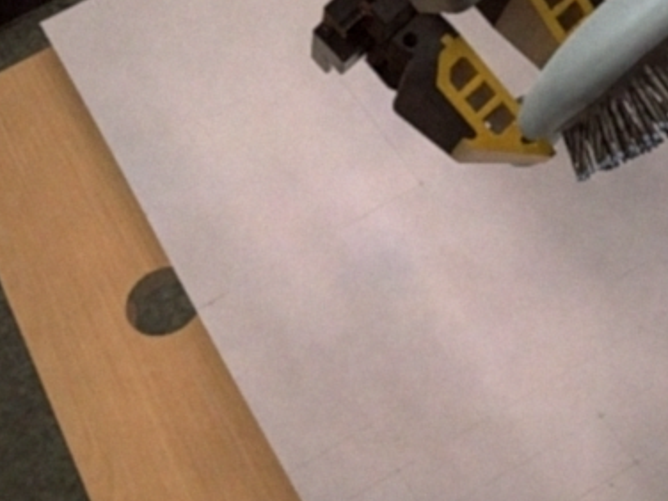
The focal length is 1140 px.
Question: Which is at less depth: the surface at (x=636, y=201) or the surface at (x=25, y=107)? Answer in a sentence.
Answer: The closer one is the surface at (x=636, y=201).

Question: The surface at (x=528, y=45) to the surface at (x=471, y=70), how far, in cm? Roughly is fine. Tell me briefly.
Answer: Around 4 centimetres.

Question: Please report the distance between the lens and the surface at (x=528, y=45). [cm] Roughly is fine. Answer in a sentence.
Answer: That's 46 centimetres.

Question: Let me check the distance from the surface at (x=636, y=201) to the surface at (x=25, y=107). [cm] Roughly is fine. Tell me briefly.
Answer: Estimated: 42 centimetres.

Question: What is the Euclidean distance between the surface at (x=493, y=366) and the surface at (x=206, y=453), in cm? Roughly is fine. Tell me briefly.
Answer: ~16 centimetres

